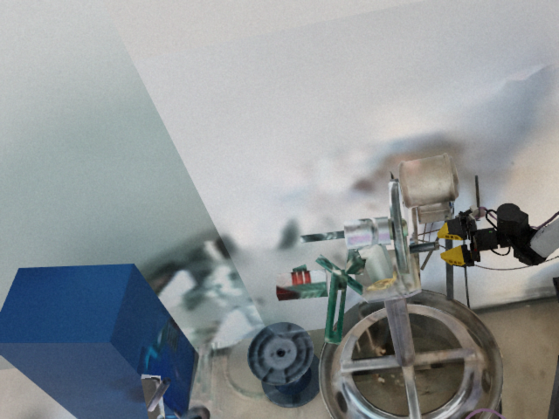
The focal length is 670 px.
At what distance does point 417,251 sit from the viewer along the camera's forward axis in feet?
5.763

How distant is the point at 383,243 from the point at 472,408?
0.838m

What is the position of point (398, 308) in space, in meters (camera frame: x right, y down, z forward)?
(0.352, 0.292, 1.976)

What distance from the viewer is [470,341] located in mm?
2317

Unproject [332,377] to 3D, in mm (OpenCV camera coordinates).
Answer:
(192, 610, 2430)

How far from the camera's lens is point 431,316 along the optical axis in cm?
239.3

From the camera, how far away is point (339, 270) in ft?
6.008

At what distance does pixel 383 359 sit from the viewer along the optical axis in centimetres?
231.6

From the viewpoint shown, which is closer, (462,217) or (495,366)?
(462,217)

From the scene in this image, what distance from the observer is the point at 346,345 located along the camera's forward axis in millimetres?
2416

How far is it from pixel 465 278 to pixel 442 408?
46.6 cm

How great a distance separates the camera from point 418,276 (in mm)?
1864

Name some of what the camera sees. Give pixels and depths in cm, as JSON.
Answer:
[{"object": "empty grey spool", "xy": [283, 346], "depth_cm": 258.1}, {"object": "wheel rim machine stand", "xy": [392, 306], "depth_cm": 196.9}]

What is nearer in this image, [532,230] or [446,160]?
[532,230]

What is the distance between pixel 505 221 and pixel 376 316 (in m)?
0.919

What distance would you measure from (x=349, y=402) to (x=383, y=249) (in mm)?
783

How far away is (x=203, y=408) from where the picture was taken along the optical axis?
259.0 cm

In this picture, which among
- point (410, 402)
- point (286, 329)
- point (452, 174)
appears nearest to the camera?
point (452, 174)
